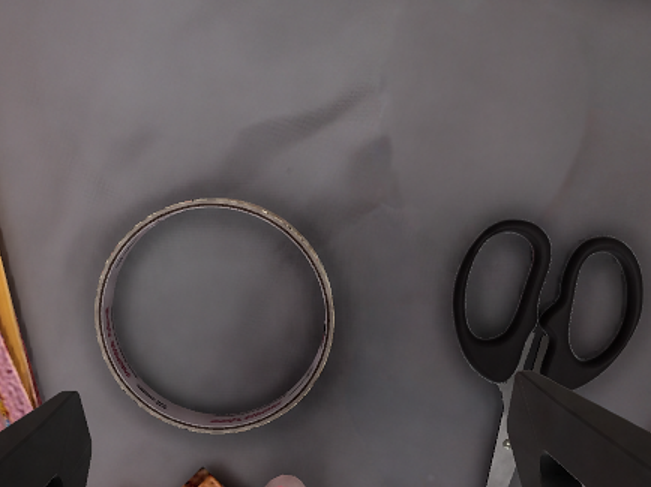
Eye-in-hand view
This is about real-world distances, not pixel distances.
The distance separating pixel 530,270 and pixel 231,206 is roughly 103 millimeters.
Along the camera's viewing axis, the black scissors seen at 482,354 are 213 millimeters out.
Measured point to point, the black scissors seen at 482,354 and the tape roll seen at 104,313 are 129 millimeters apart.
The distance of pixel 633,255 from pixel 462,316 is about 59 millimeters.
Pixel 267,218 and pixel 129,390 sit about 76 millimeters from each other.
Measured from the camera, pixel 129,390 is 209 millimeters away.
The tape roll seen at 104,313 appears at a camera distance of 208 millimeters.
